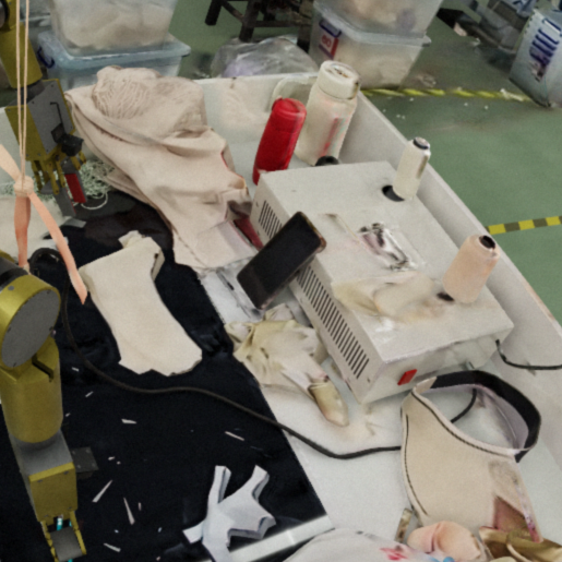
The surface at (132,527) lies at roughly seven hundred thirty-four millimetres from the camera.
Taking depth into account, the black phone at (279,268) and the cream sun visor at (456,475) are four hundred two millimetres apart.
The white branching offcut at (247,518) is at a depth of seven hundred sixty-one millimetres.
